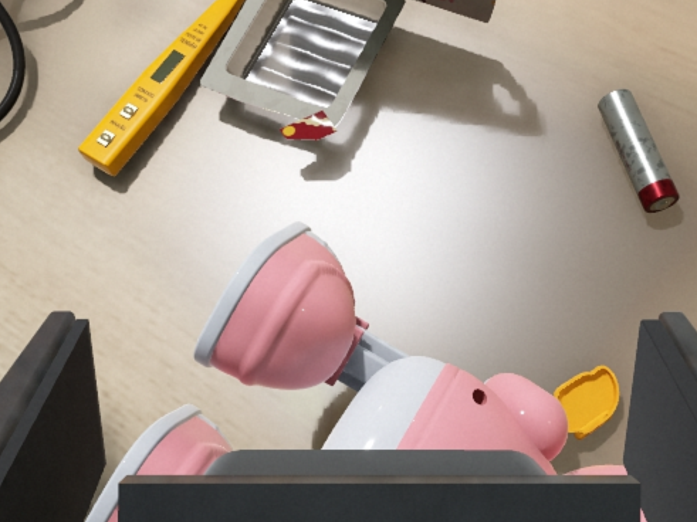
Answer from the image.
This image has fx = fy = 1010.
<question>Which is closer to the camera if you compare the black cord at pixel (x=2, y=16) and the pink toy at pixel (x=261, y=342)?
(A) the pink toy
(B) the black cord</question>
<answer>A</answer>
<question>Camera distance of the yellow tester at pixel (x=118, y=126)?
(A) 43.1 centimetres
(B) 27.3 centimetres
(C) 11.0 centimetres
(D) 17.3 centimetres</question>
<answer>A</answer>
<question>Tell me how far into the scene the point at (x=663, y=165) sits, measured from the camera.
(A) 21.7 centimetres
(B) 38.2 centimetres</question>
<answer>B</answer>
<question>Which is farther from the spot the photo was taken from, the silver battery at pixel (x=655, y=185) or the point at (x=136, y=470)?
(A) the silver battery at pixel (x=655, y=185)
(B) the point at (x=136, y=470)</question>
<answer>A</answer>
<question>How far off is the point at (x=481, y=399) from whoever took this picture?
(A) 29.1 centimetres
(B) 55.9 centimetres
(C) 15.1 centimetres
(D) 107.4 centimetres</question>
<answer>A</answer>
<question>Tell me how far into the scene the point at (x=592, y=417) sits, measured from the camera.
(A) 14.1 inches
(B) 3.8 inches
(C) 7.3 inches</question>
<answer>A</answer>
